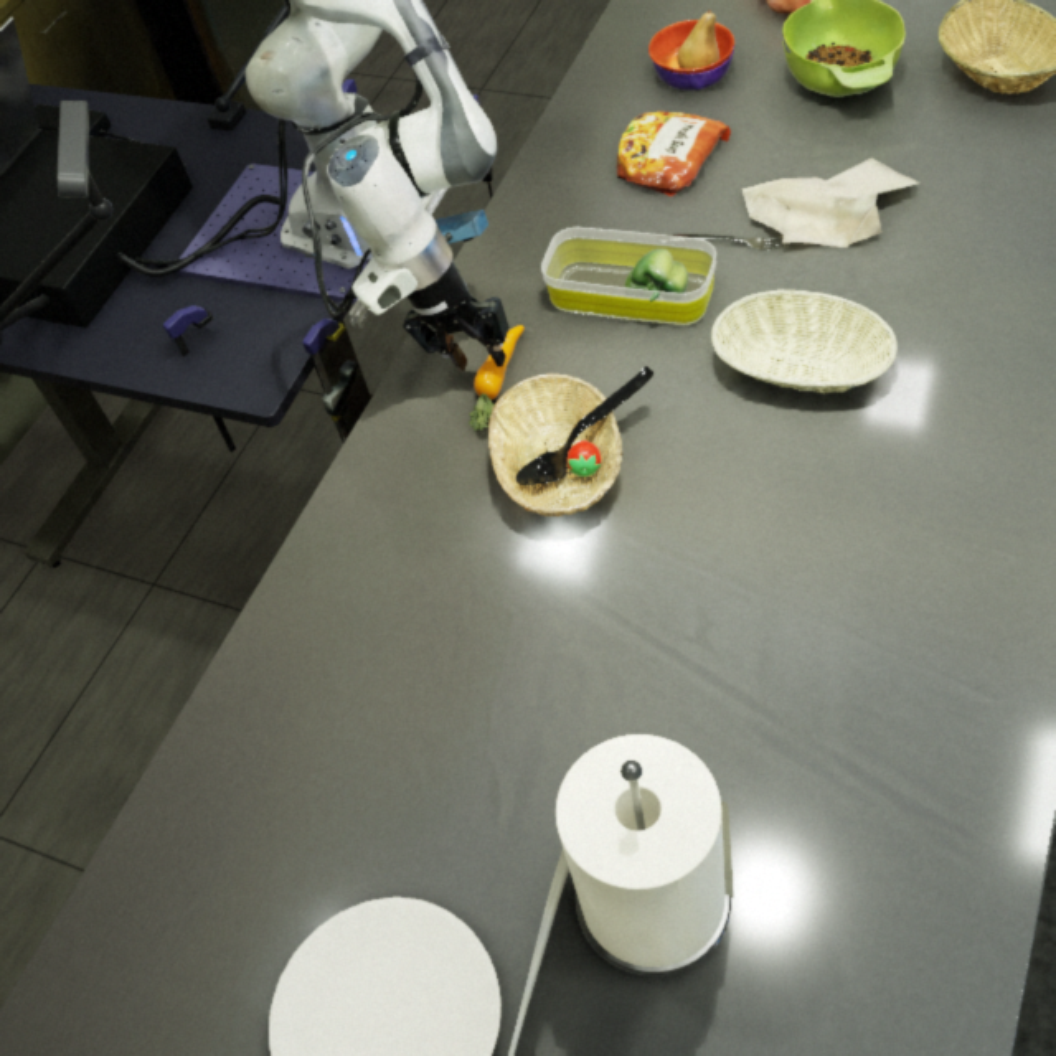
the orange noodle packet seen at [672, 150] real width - 0.14 m
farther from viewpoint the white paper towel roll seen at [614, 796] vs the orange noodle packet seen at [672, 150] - the orange noodle packet
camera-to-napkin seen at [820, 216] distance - 1.82 m
